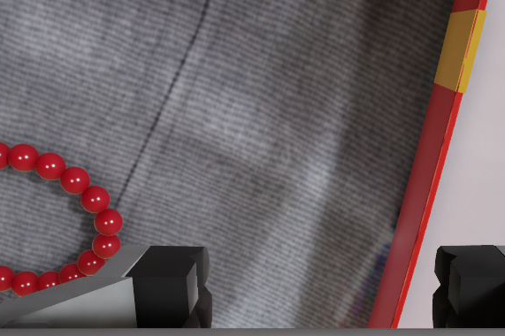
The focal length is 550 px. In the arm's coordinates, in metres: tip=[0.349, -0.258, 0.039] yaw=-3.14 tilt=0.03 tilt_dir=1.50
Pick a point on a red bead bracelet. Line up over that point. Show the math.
Red bead bracelet: at (72, 176)
Where the gripper would land: (319, 167)
Offset right in the picture ≈ -0.083 m
Offset up in the picture ≈ -0.001 m
Picture right, in the arm's axes = (cos(yaw), sin(yaw)) = (cos(-3.14), sin(-3.14)) = (-1.000, -0.002)
Picture up, in the arm's axes = (-sin(yaw), cos(yaw)) = (0.002, -1.000)
Move = offset right × picture right + offset up × picture up = -0.083 × (-1.000, -0.002) + (-0.001) × (0.002, -1.000) = (0.083, 0.001) m
New position = tip + move = (0.349, -0.258) + (0.083, 0.001) = (0.432, -0.257) m
Distance to move = √(0.083² + 0.001²) = 0.083 m
Lined up already (within 0.02 m)? 0.083 ≥ 0.02, so no
